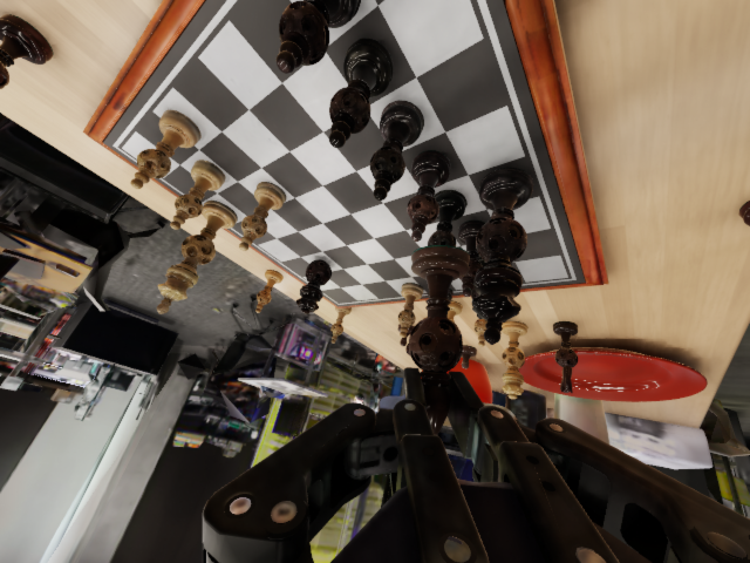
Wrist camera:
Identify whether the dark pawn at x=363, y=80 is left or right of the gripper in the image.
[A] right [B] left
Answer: B
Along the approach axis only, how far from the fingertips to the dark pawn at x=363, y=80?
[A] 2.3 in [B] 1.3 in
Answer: B
